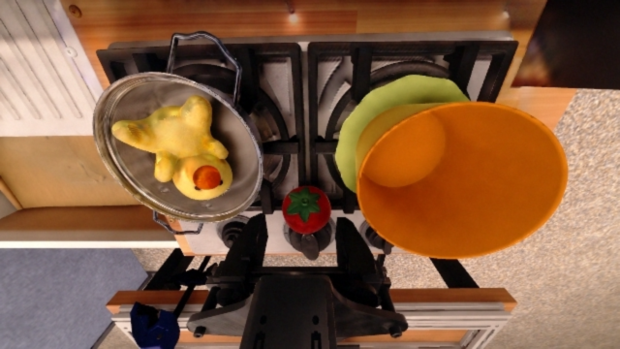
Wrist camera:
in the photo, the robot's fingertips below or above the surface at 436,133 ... below
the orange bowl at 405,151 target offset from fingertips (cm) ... 7.4 to the right / 5.4 up / 2.0 forward
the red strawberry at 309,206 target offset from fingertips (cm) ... 0.6 to the right / 1.3 up / 1.0 forward
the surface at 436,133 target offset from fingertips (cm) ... 9.1 to the right / 6.8 up / 1.9 forward
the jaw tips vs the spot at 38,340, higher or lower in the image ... higher
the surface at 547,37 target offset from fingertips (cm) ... 16.6 to the right / 12.4 up / 5.1 forward
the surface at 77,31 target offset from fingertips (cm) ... 16.2 to the left / 12.9 up / 6.4 forward
